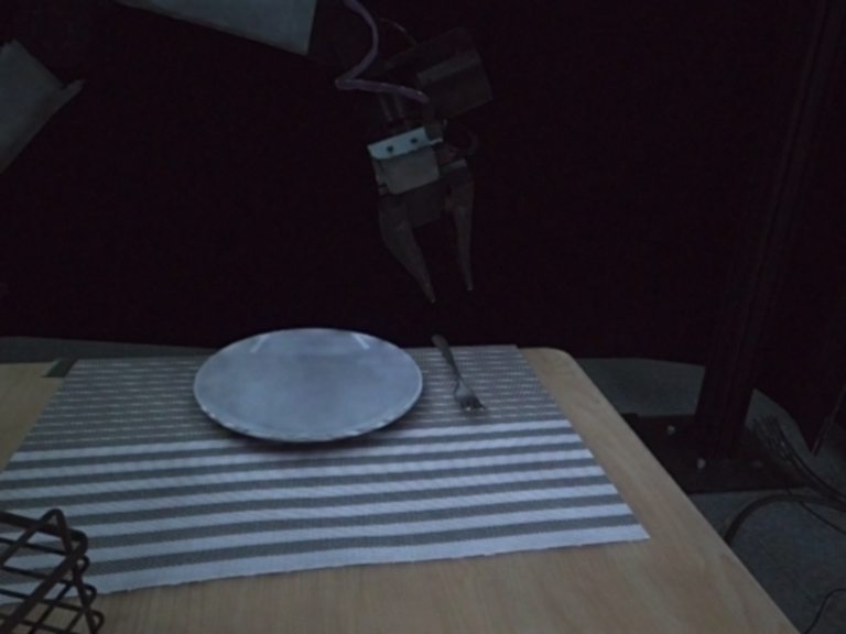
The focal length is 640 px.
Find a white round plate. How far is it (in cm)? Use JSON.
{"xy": [356, 369], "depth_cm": 63.0}
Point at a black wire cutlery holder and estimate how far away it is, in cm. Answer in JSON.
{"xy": [83, 542], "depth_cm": 25.4}
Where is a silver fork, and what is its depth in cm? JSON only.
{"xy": [469, 395], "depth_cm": 59.9}
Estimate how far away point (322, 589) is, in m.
0.389
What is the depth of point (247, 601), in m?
0.377
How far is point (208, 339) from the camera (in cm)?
155.4
